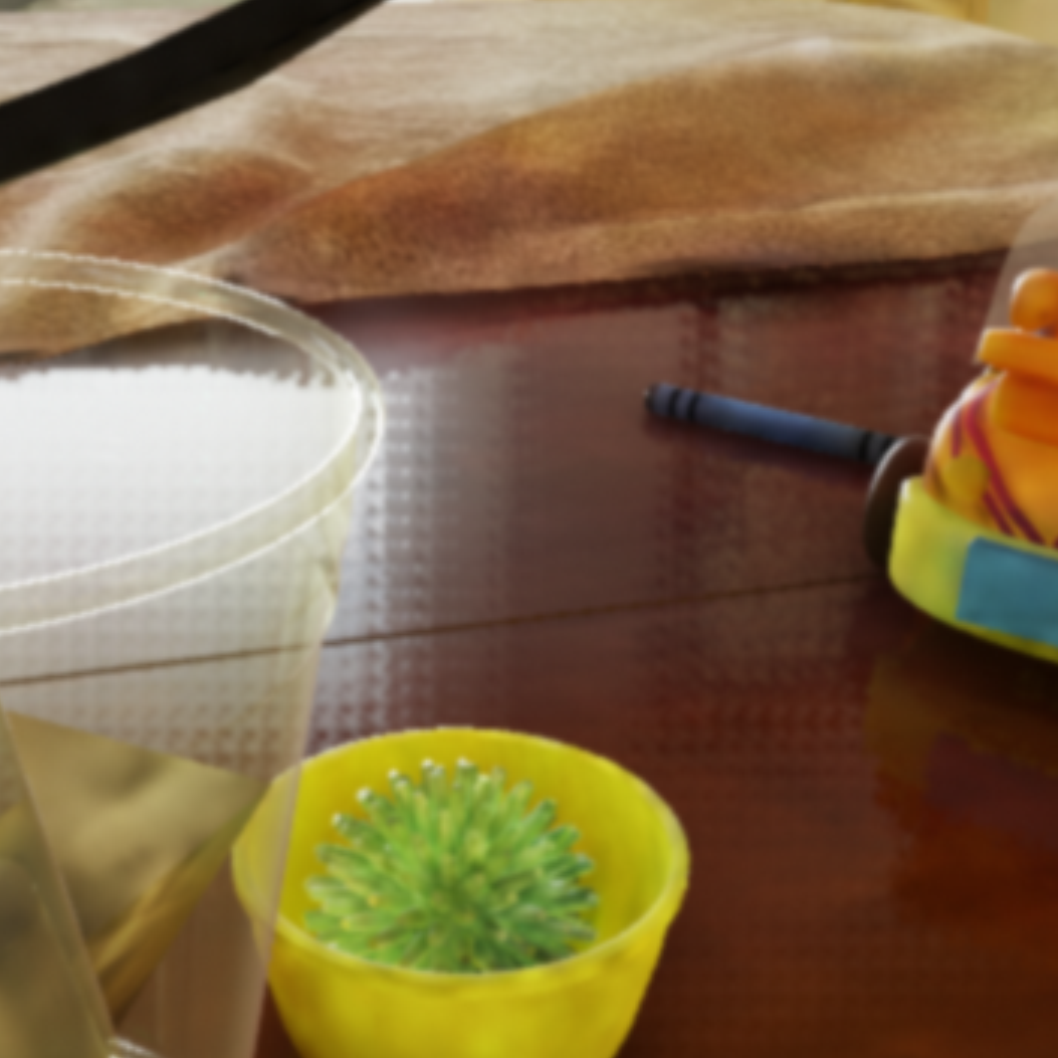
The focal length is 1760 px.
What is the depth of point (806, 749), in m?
0.316
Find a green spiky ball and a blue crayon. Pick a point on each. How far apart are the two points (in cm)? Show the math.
Green spiky ball: pixel (465, 860), depth: about 22.1 cm
Blue crayon: pixel (863, 447), depth: about 43.0 cm
Gap in the image plane: about 12.6 cm
Depth gap = 43.0 - 22.1 = 20.9 cm
Total distance = sqrt(gap in the image plane^2 + depth gap^2) = sqrt(12.6^2 + 20.9^2) = 24.4 cm
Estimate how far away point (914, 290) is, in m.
0.561
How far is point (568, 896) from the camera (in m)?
0.225
